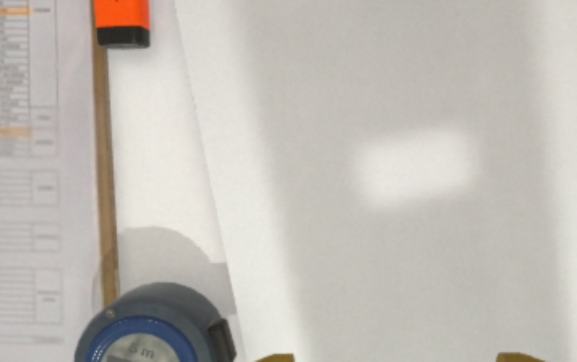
**Tell me how far into the scene the spot at x=276, y=268 sits, measured from the camera.**
around 26.0 centimeters

**Let me know how far beyond the spot at x=530, y=125 the spot at x=96, y=228 sits along the viewing direction.**
around 5.8 centimeters

**For this image, is the spot at x=64, y=7 less than 14 centimeters away from the camera?**
no

**For this image, determine the depth of the spot at x=156, y=325.**
around 24.9 centimeters

**Find out if the spot at x=334, y=340 is farther than 20 centimeters from the camera**
yes

**Judging from the image, how far is the spot at x=334, y=340 from the spot at x=96, y=228?**
around 14.4 centimeters

